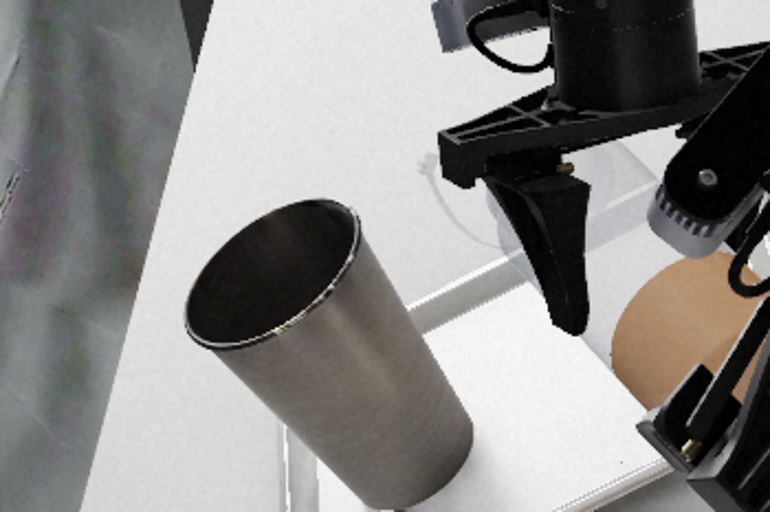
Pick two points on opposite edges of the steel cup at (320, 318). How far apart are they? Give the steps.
Real span ≈ 14.1 cm
Edges: (233, 236), (468, 458)
Span in the image = sqrt((468 - 233)^2 + (458 - 236)^2) = 323 px
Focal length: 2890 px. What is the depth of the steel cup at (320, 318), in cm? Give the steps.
Distance from the camera = focal length * real span / span in the image = 2890 * 14.1 / 323 = 126.2 cm
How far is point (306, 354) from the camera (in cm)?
119.8
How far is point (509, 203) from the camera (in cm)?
114.8
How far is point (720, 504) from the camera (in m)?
0.845
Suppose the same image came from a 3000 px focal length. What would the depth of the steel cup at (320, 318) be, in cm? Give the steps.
Distance from the camera = focal length * real span / span in the image = 3000 * 14.1 / 323 = 131.0 cm
